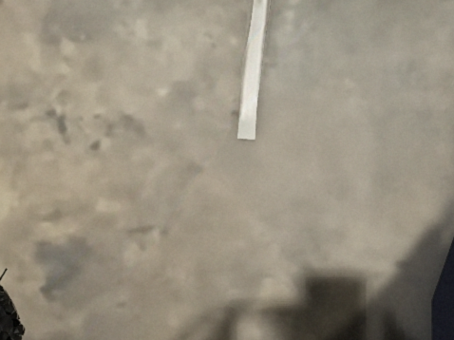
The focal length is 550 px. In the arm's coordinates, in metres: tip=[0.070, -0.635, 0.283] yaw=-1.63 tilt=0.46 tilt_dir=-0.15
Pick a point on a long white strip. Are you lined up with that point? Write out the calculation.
Long white strip: pixel (258, 9)
Where the gripper would land: (277, 190)
Error right in the image ≈ -0.016 m
Error up in the image ≈ 0.122 m
Image right, in the arm's axes = (cos(yaw), sin(yaw)) = (cos(-1.63), sin(-1.63)) = (-0.059, -0.998)
Image up, in the arm's axes = (-sin(yaw), cos(yaw)) = (0.998, -0.059)
Move = error right · image right + error up · image up = -0.016 · (-0.059, -0.998) + 0.122 · (0.998, -0.059) = (0.123, 0.009) m
Target = tip + move = (0.070, -0.635) + (0.123, 0.009) = (0.193, -0.626) m
Length of the move = √(0.123² + 0.009²) = 0.123 m
Lined up (within 0.02 m)? 0.123 ≥ 0.02, so no
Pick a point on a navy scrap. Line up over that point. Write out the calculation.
Navy scrap: pixel (444, 334)
Where the gripper would land: (277, 190)
Error right in the image ≈ 0.120 m
Error up in the image ≈ -0.097 m
Image right, in the arm's axes = (cos(yaw), sin(yaw)) = (cos(-1.63), sin(-1.63)) = (-0.059, -0.998)
Image up, in the arm's axes = (-sin(yaw), cos(yaw)) = (0.998, -0.059)
Move = error right · image right + error up · image up = 0.120 · (-0.059, -0.998) + (-0.097) · (0.998, -0.059) = (-0.104, -0.114) m
Target = tip + move = (0.070, -0.635) + (-0.104, -0.114) = (-0.034, -0.749) m
Length of the move = √((-0.104)² + (-0.114)²) = 0.154 m
Lined up before moving (within 0.02 m)? 0.154 ≥ 0.02, so no
